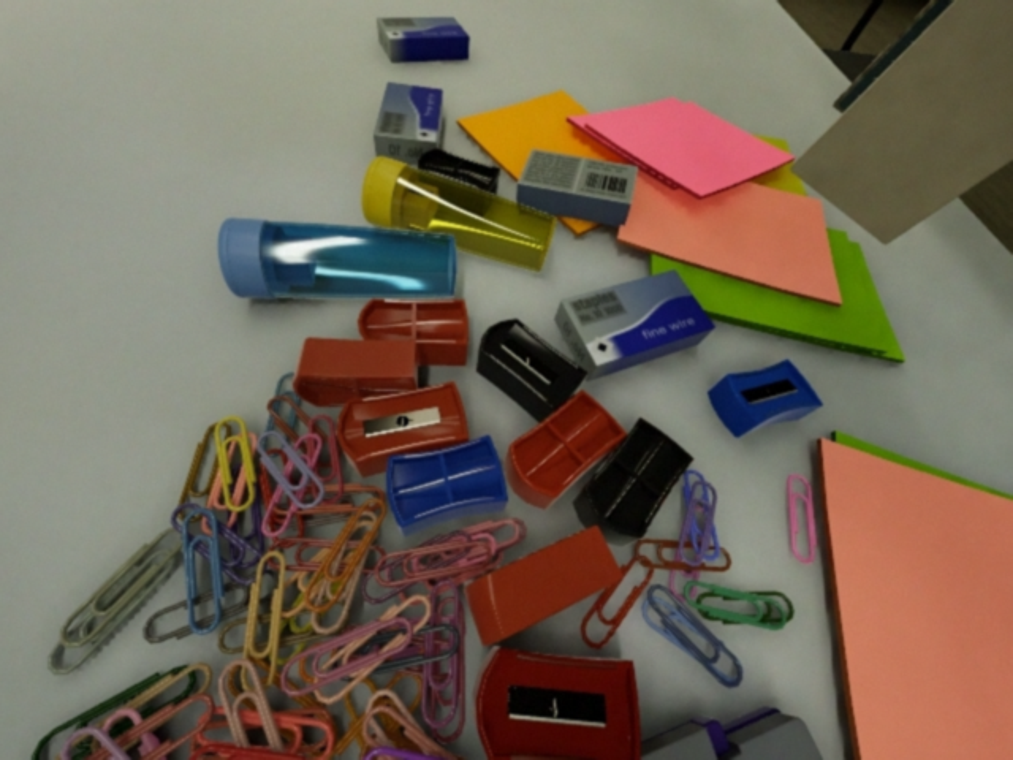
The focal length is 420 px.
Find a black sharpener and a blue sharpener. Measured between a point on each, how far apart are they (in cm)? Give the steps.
Black sharpener: at (524, 374), depth ≈ 13.6 cm
Blue sharpener: at (730, 402), depth ≈ 14.4 cm
Difference across the image ≈ 7.2 cm
Depth difference = 14.4 - 13.6 = 0.8 cm
Straight-line distance = sqrt(difference across the image^2 + depth difference^2) = sqrt(7.2^2 + 0.8^2) = 7.2 cm
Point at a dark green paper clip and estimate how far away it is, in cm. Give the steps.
Pixel: (766, 599)
Edges: (684, 594), (784, 617)
Size in pixels = sqrt((784 - 684)^2 + (617 - 594)^2) = 103 px
Real size ≈ 2.9 cm
Depth = focal length * real size / size in pixels = 420 * 2.9 / 103 = 11.8 cm
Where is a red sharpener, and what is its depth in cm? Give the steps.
Pixel: (562, 577)
Edges: (472, 617), (610, 552)
Size in pixels = sqrt((610 - 472)^2 + (617 - 552)^2) = 153 px
Real size ≈ 3.6 cm
Depth = focal length * real size / size in pixels = 420 * 3.6 / 153 = 9.9 cm
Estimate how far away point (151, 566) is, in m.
0.105
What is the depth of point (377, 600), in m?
0.100
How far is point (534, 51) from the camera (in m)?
0.294
